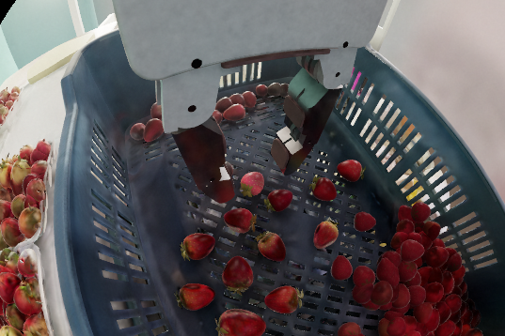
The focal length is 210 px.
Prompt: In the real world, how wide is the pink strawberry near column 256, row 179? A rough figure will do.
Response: 3cm.

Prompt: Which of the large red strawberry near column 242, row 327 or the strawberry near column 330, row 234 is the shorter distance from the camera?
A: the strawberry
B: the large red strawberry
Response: B: the large red strawberry

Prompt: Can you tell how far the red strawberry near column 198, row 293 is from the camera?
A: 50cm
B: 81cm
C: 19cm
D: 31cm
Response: C: 19cm

